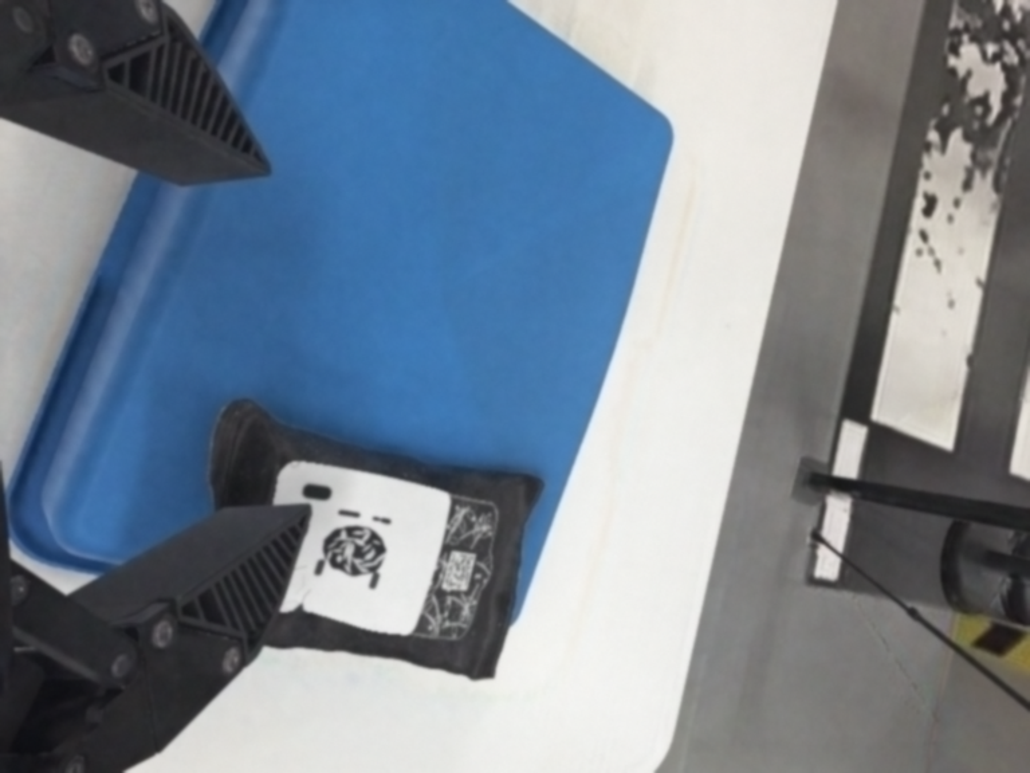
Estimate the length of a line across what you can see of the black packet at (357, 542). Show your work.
Real size ≈ 7.4 cm
Edges: (330, 651), (380, 451)
Size in pixels = √((380 − 330)² + (651 − 451)²) = 206 px
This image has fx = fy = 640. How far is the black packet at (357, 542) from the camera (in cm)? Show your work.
Distance = focal length × real size ÷ size in pixels = 640 × 7.4 ÷ 206 = 23.0 cm
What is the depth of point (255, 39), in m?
0.25
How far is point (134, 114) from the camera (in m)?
0.12
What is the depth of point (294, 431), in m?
0.23
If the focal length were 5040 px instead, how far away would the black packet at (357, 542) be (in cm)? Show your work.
Distance = focal length × real size ÷ size in pixels = 5040 × 7.4 ÷ 206 = 181.0 cm
